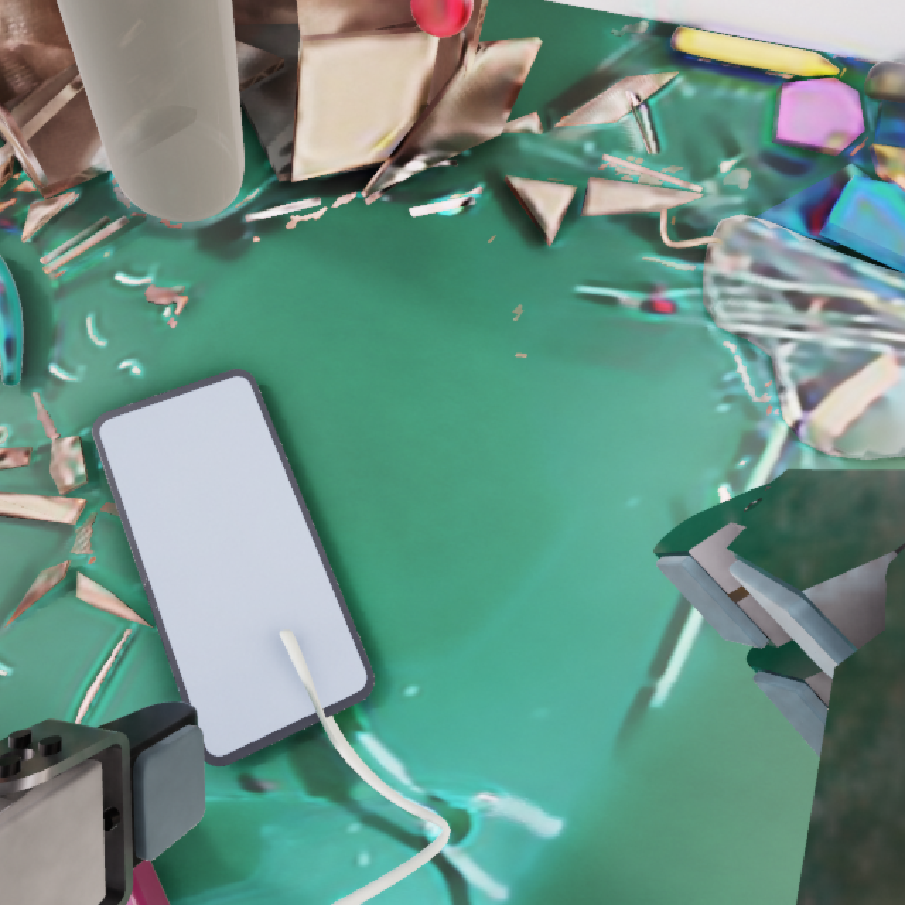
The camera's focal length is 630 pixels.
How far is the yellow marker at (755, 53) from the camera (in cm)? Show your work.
Physical span ≈ 11.0 cm
Opposite edges: (671, 38), (838, 69)
Span in the image = √((838 - 671)² + (69 - 38)²) = 170 px
Distance from the camera = focal length × physical span / span in the image = 630 × 11.0 / 170 = 40.8 cm
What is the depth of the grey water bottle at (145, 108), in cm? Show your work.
Physical span ≈ 6.1 cm
Opposite edges: (93, 113), (240, 101)
Span in the image = √((240 - 93)² + (113 - 101)²) = 147 px
Distance from the camera = focal length × physical span / span in the image = 630 × 6.1 / 147 = 26.1 cm
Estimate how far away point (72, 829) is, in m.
0.112
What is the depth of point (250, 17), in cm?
34.3
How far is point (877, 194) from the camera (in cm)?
35.7
